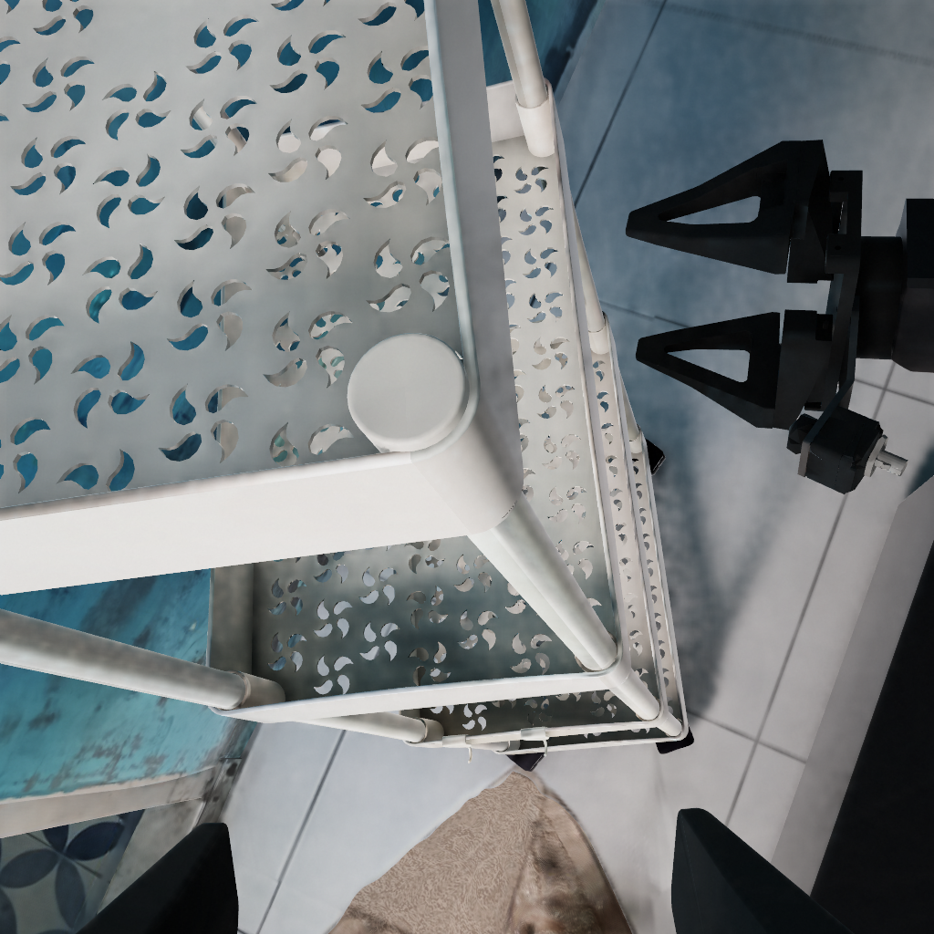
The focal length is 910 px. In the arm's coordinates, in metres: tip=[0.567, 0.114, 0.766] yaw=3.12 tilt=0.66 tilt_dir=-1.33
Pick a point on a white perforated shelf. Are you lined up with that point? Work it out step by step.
White perforated shelf: pixel (440, 430)
Spot straight below the gripper: (627, 729)
Offset right in the image ≈ -0.004 m
Offset up in the image ≈ 0.057 m
Image right, in the arm's axes = (cos(yaw), sin(yaw)) = (cos(3.12), sin(3.12)) = (-1.000, 0.022)
Image up, in the arm's axes = (-sin(yaw), cos(yaw)) = (-0.022, -1.000)
Move = offset right · image right + offset up · image up = -0.004 · (-1.000, 0.022) + 0.057 · (-0.022, -1.000) = (0.003, -0.057) m
Target = tip + move = (0.567, 0.114) + (0.003, -0.057) = (0.570, 0.057) m
Length of the move = √(0.003² + (-0.057)²) = 0.057 m
Lined up (within 0.02 m)? 0.057 ≥ 0.02, so no
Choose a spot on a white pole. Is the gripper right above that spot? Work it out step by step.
White pole: pixel (527, 57)
Spot straight below the gripper: (627, 729)
Offset right in the image ≈ -0.011 m
Offset up in the image ≈ 0.329 m
Image right, in the arm's axes = (cos(yaw), sin(yaw)) = (cos(3.12), sin(3.12)) = (-1.000, 0.022)
Image up, in the arm's axes = (-sin(yaw), cos(yaw)) = (-0.022, -1.000)
Move = offset right · image right + offset up · image up = -0.011 · (-1.000, 0.022) + 0.329 · (-0.022, -1.000) = (0.004, -0.329) m
Target = tip + move = (0.567, 0.114) + (0.004, -0.329) = (0.571, -0.215) m
Length of the move = √(0.004² + (-0.329)²) = 0.329 m
Lined up (within 0.02 m)? 0.329 ≥ 0.02, so no
